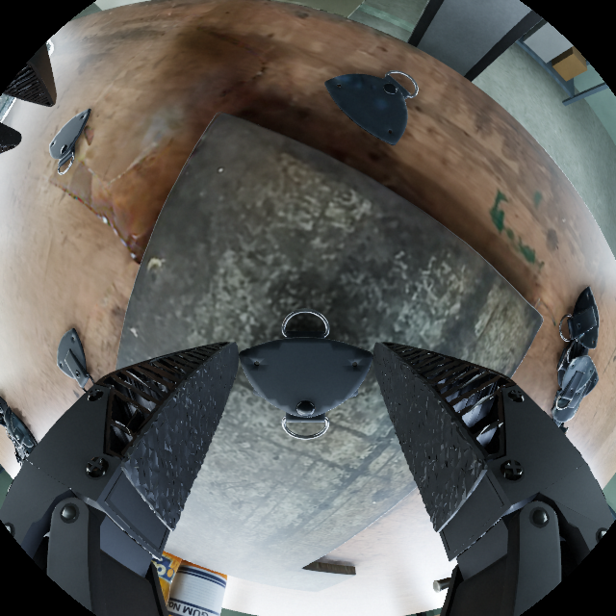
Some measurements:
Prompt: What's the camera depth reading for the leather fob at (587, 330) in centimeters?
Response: Roughly 12.1 cm

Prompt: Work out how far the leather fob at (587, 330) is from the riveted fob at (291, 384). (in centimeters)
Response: Roughly 24.0 cm

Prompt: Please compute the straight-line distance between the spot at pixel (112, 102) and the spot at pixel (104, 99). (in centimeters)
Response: Roughly 1.2 cm

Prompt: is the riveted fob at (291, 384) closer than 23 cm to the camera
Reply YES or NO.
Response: YES

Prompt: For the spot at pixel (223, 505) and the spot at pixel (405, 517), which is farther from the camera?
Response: The spot at pixel (405, 517)

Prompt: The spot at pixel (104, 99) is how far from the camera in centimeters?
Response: Roughly 9.9 cm

